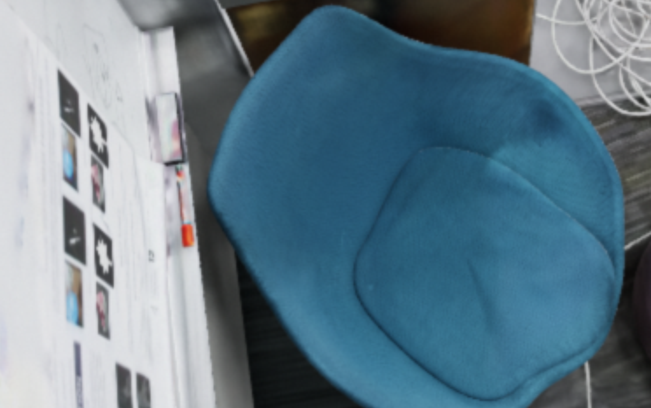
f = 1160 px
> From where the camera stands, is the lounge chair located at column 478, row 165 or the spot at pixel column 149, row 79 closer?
The spot at pixel column 149, row 79.
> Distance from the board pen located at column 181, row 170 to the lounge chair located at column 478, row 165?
Roughly 70 cm.
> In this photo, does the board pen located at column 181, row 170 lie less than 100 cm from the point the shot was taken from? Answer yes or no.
No.
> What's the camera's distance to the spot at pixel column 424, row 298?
Roughly 234 cm.
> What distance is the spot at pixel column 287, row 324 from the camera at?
Roughly 218 cm.
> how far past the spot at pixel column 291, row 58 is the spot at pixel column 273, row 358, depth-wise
Roughly 61 cm.
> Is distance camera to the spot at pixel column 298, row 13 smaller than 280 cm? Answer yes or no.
Yes.
